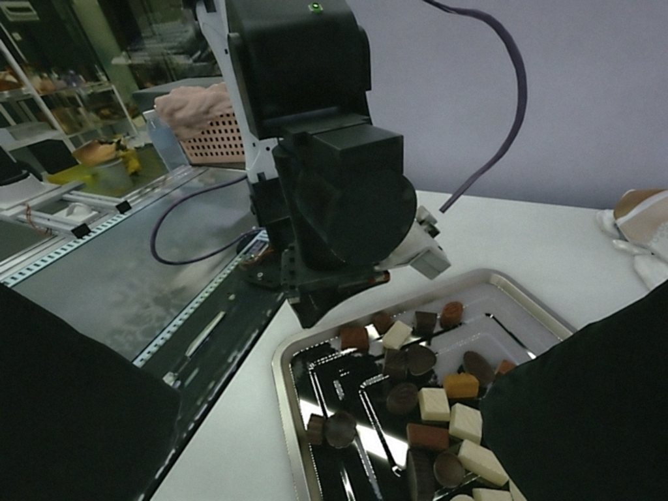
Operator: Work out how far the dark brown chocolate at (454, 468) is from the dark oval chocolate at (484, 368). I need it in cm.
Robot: About 10.2 centimeters.
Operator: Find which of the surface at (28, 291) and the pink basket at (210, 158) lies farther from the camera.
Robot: The pink basket at (210, 158).
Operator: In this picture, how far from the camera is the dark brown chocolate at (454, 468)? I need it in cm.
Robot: About 23.1 centimeters.
